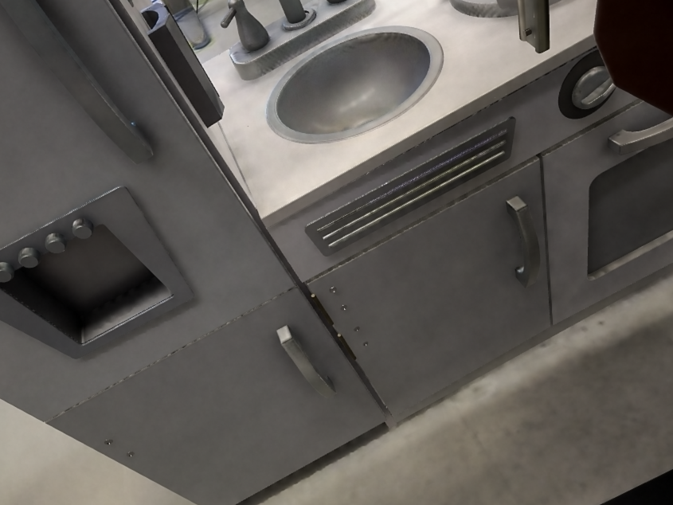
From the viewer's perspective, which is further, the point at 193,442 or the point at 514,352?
the point at 514,352

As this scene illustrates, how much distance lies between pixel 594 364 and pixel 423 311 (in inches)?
11.08

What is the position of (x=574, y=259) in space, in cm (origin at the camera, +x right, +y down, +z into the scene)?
(26.7, 0.8, 59.9)

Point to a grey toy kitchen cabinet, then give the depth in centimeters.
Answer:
[262, 409], 56.2 centimeters

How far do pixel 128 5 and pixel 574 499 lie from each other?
63.8 cm

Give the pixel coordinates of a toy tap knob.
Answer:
(255, 41)

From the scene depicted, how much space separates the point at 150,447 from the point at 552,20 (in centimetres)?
53.6

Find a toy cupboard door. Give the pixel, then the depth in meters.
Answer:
(479, 276), 0.556 meters

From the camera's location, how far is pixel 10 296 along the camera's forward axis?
363 millimetres

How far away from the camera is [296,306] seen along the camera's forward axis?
47.8 cm

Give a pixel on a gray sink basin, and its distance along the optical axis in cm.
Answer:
[392, 65], 52.9 cm

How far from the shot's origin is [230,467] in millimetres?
612

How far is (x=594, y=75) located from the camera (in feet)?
1.406

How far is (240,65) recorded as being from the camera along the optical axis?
53.7cm

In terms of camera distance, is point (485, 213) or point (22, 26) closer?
point (22, 26)

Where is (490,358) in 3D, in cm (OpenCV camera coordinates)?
(19.7, 13.6, 67.9)

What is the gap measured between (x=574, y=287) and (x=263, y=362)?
1.260 ft

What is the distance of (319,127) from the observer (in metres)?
0.537

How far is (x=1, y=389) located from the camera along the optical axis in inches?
16.35

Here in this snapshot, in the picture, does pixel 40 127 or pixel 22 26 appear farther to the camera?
pixel 40 127

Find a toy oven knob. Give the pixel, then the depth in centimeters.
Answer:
[591, 91], 43.6 centimeters

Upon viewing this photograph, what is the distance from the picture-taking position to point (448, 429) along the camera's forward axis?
0.689 metres
